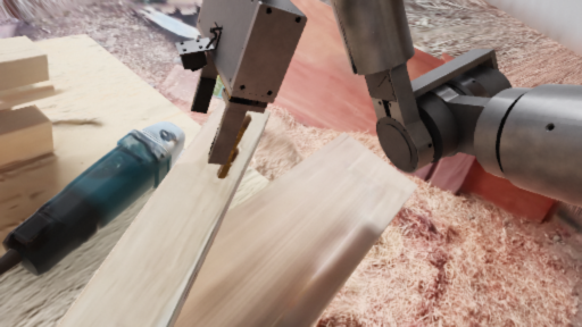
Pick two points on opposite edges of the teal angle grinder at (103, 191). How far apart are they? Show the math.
True span ≈ 25.6 cm
Opposite edges: (18, 264), (180, 127)
Span in pixels = sqrt((180 - 18)^2 + (264 - 127)^2) = 212 px
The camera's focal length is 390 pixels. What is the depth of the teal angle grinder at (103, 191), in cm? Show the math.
Depth = focal length * true span / span in pixels = 390 * 25.6 / 212 = 47.1 cm
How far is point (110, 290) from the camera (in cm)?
32.3
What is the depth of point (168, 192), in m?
0.420
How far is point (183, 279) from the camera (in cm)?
35.2
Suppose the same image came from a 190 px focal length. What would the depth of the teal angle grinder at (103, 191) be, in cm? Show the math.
Depth = focal length * true span / span in pixels = 190 * 25.6 / 212 = 22.9 cm
